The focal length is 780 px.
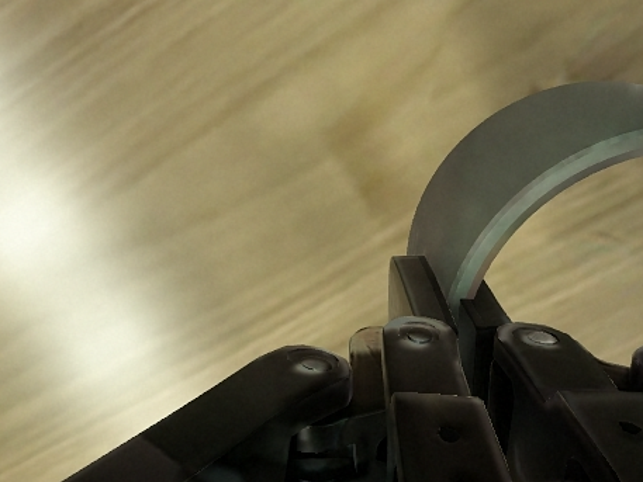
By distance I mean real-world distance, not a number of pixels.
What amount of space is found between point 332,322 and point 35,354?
0.11 meters

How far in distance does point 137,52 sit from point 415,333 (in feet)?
0.56

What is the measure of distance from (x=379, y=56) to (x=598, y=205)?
95 millimetres

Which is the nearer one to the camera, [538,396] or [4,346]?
[538,396]

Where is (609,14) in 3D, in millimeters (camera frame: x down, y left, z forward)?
(-74, -94, 259)

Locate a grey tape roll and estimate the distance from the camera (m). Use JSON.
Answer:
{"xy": [449, 221], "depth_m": 0.158}

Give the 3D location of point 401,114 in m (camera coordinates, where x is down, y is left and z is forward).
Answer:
(-0.043, -0.027, 0.267)

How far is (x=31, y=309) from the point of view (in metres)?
0.29

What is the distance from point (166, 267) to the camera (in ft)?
0.93

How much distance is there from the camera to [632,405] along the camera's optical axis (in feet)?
0.33

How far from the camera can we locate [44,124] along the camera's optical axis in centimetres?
26.3

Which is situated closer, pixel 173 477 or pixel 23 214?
pixel 173 477

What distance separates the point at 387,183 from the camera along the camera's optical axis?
0.903ft

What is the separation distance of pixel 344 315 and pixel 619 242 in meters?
0.10

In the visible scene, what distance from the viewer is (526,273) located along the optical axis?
0.29 m

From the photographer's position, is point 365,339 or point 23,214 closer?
point 365,339

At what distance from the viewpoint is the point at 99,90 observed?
0.26m

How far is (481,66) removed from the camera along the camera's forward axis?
0.862 feet
